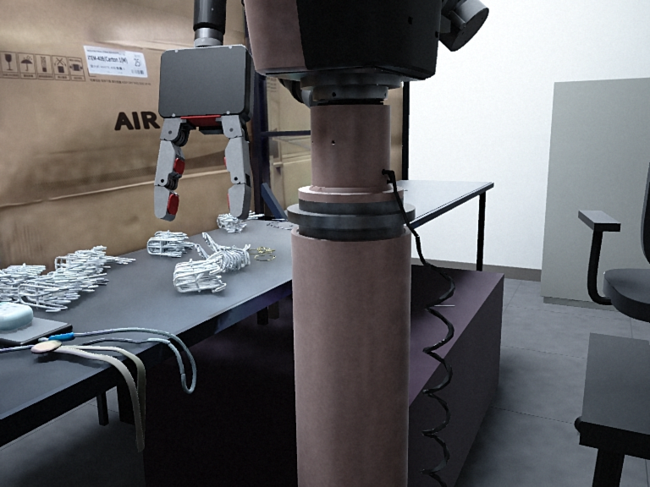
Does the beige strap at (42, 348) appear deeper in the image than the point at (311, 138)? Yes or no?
no
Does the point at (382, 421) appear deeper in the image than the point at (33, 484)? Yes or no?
no
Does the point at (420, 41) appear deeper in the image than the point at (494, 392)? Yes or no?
no
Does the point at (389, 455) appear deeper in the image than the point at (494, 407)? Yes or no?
no
